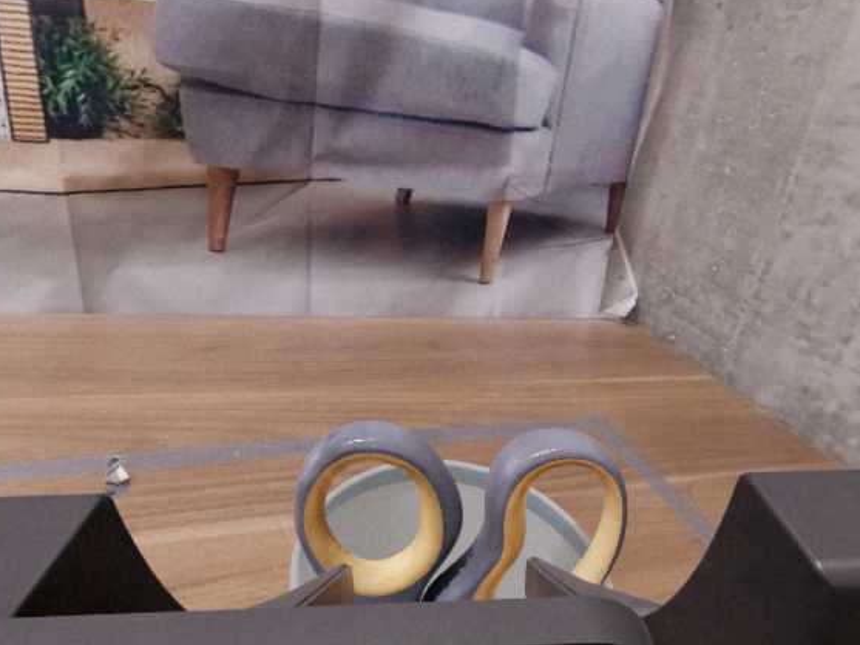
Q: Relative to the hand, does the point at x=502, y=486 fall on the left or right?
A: right
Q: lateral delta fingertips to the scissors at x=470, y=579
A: right 0.3 in
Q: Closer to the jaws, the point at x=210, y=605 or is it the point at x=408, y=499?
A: the point at x=408, y=499
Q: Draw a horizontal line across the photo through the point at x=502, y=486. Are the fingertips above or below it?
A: below
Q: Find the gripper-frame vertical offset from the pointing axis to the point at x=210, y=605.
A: down 7.1 in
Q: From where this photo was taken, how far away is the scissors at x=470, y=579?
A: about 6.4 in
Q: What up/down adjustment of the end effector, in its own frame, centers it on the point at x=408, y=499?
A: down 1.2 in
